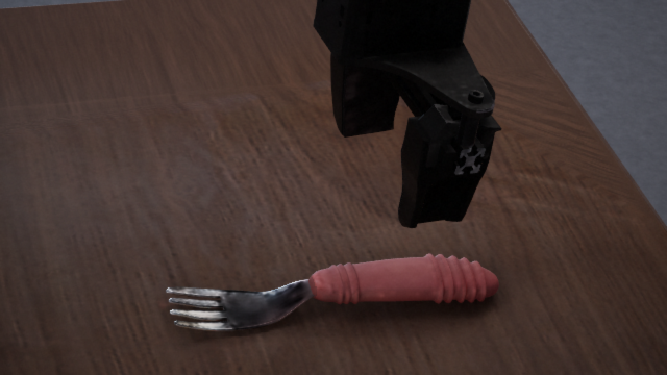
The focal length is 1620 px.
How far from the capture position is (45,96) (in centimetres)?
75.7

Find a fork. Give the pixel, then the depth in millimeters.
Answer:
(400, 272), 652 millimeters

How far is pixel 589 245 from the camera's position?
0.705 metres

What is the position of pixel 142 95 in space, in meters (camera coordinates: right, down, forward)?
(-0.091, -0.044, 0.765)

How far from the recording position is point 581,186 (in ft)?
2.426

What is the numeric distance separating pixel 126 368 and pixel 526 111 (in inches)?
10.36

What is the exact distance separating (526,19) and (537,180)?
4.573ft

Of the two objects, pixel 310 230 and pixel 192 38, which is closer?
pixel 310 230

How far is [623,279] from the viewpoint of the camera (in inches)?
27.11

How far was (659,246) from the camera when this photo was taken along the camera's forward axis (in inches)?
27.93

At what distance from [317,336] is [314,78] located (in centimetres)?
18.7

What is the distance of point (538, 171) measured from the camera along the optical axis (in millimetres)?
746

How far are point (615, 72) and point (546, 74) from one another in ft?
4.058

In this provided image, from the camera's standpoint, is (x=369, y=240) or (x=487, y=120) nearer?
(x=487, y=120)

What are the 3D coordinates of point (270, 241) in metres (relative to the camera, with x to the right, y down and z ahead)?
(-0.027, 0.023, 0.687)

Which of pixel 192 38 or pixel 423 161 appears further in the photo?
pixel 192 38

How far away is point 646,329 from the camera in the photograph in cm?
66.4

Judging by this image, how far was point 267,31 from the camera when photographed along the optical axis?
82.2 centimetres
